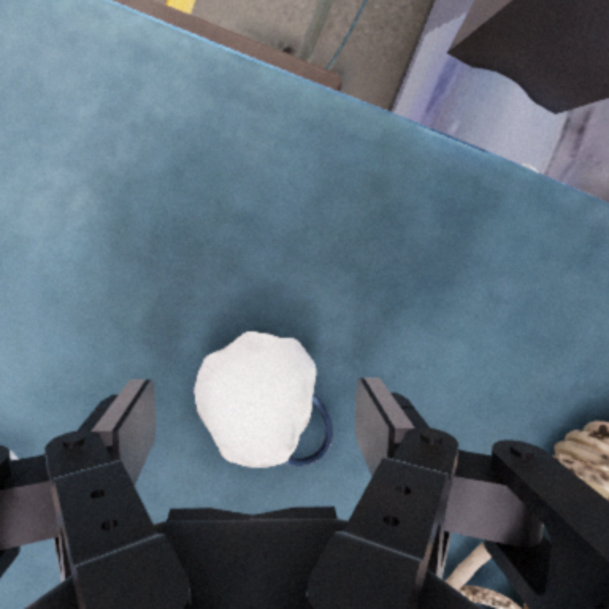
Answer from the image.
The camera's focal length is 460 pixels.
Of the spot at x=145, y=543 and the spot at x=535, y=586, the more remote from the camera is the spot at x=535, y=586.
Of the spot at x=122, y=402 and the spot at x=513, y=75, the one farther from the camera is the spot at x=513, y=75.
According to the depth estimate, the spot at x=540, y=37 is 40.2 cm from the camera.
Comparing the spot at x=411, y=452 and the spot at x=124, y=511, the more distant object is the spot at x=411, y=452.
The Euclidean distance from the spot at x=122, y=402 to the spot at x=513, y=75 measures 51.5 cm.
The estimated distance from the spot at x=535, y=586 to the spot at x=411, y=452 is 3.2 cm.
